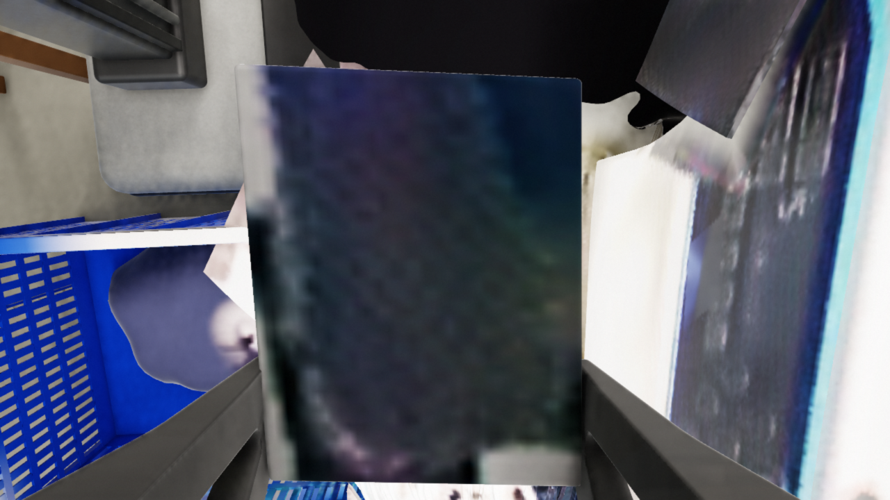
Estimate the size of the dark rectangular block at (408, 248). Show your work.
Actual size ≈ 7.4 cm
Edge pixels: (408, 71), (408, 483)
Apparent size = 483 − 71 = 412 px
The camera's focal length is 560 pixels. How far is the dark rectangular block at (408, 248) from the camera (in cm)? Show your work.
Depth = focal length × actual size ÷ apparent size = 560 × 7.4 ÷ 412 = 10.1 cm
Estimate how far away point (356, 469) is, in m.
0.103
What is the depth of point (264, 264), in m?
0.097
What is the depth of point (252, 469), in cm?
9.8
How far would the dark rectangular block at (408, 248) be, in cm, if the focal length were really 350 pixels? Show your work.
Depth = focal length × actual size ÷ apparent size = 350 × 7.4 ÷ 412 = 6.3 cm
